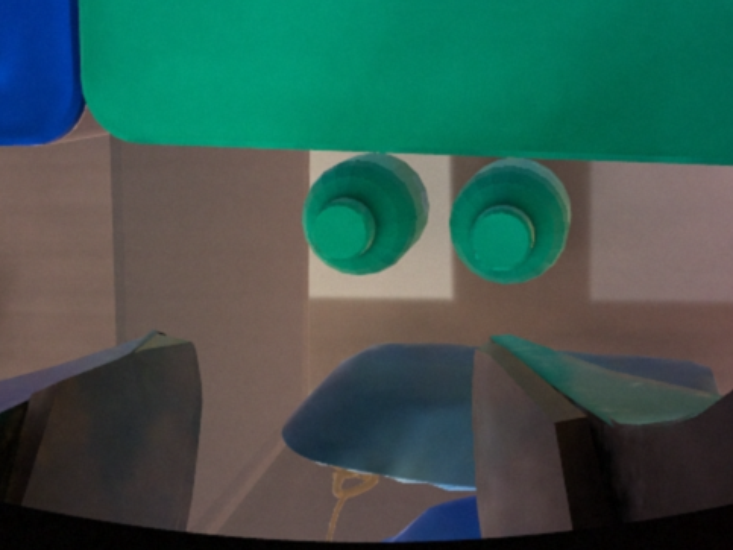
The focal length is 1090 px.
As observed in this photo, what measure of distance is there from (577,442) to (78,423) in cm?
3.7

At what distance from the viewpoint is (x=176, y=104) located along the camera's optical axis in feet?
0.51

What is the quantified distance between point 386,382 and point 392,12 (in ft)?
0.33

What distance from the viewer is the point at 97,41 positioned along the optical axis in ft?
0.52

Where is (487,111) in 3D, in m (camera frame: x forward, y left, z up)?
(0.147, -0.016, 0.022)

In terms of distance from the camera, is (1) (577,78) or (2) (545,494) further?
(1) (577,78)

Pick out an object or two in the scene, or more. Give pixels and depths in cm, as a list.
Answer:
- blue pouch (377, 398): 21.9 cm

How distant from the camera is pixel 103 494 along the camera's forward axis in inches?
3.56

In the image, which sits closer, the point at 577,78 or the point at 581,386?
the point at 581,386

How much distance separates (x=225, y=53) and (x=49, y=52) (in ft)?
0.09

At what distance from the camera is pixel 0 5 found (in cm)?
16.0

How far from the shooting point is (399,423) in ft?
0.69

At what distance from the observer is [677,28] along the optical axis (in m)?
0.14

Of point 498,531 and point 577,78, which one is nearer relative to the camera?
point 498,531

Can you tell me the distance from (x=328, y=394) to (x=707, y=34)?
115 mm

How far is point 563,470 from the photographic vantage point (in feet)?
0.23

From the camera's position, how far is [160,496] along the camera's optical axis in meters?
0.11

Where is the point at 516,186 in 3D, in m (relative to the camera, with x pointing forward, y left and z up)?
(0.231, -0.032, 0.019)
